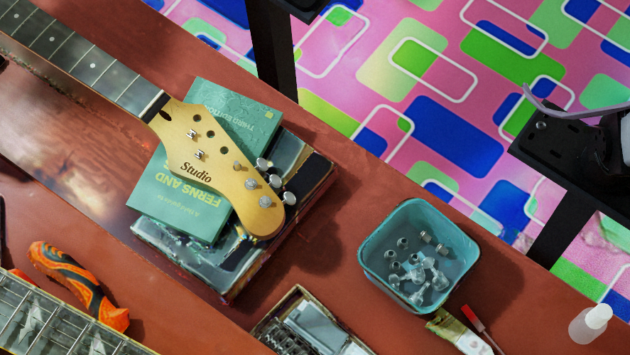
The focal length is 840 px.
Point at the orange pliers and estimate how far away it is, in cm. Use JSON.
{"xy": [63, 274], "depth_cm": 64.6}
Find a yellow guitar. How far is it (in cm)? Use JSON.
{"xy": [25, 315], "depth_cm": 59.1}
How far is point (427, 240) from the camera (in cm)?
94.8
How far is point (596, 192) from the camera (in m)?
0.96
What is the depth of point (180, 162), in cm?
90.7
